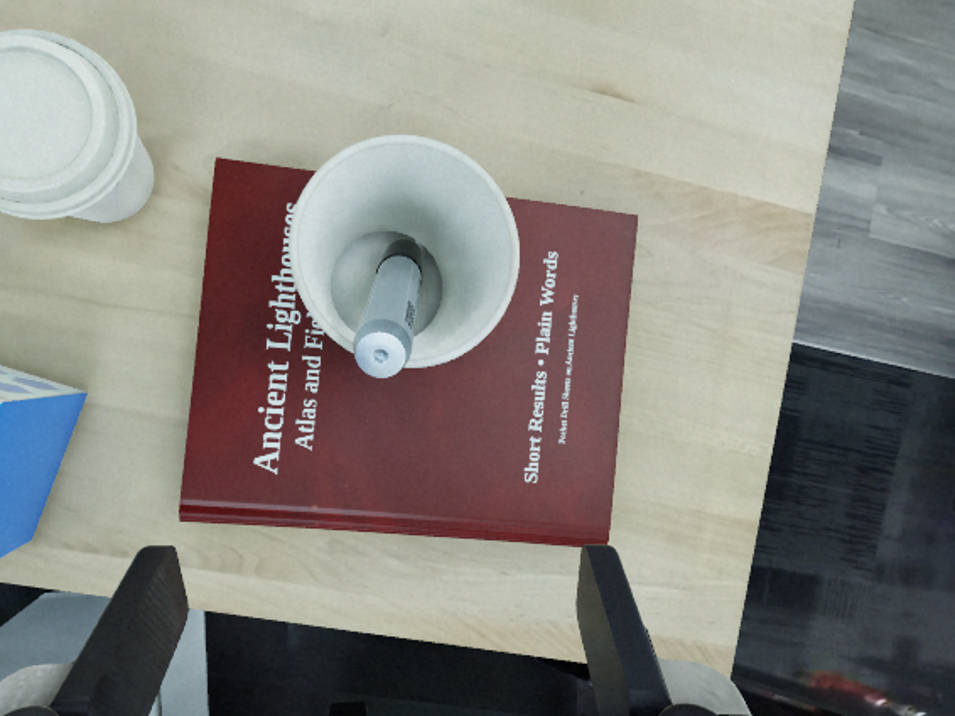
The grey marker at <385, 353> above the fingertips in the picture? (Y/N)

Y

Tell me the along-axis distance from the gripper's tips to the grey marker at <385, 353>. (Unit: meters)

0.075

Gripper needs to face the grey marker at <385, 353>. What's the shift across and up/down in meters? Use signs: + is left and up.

+0.004, +0.015

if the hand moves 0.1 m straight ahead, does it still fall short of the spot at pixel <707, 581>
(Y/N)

Y

